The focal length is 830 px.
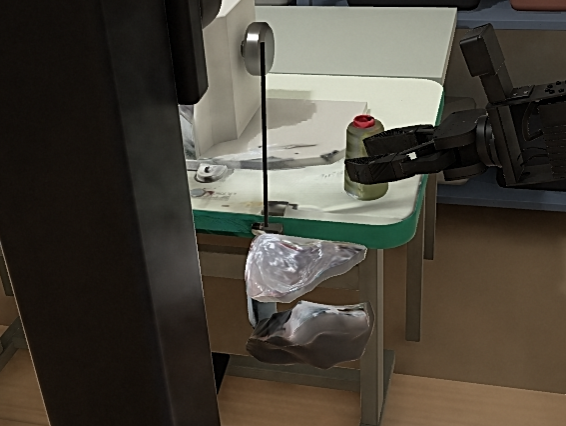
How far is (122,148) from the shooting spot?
72.5cm

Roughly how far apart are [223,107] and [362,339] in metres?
0.438

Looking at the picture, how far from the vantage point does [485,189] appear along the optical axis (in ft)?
7.630

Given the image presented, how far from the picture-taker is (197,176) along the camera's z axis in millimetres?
1319

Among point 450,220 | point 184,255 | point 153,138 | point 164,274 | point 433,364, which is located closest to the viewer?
point 153,138

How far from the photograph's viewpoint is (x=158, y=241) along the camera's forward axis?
82.0 centimetres

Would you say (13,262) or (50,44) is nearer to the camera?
(50,44)

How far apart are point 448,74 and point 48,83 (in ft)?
6.637

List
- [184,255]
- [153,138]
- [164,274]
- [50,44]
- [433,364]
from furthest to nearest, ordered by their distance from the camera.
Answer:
[433,364], [184,255], [164,274], [153,138], [50,44]

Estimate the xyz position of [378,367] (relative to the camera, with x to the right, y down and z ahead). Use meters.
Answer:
(0.190, 0.306, 1.658)

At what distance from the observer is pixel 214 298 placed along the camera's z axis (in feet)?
7.232

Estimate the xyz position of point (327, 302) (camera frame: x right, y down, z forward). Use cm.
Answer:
(11.6, 23.1, 216.1)

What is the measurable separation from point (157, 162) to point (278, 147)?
0.572 m

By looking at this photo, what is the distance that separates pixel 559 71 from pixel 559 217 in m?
0.433

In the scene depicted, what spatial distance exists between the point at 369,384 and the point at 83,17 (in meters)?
1.175

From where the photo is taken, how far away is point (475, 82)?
100.69 inches

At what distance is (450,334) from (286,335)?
38.75 inches

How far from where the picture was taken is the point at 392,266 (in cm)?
228.4

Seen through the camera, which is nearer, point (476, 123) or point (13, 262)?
point (13, 262)

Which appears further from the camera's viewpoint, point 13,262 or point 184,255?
point 184,255

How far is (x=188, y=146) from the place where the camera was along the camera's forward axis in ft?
4.356

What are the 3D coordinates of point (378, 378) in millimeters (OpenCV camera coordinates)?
(192, 330, 1672)

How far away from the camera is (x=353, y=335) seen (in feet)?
3.909
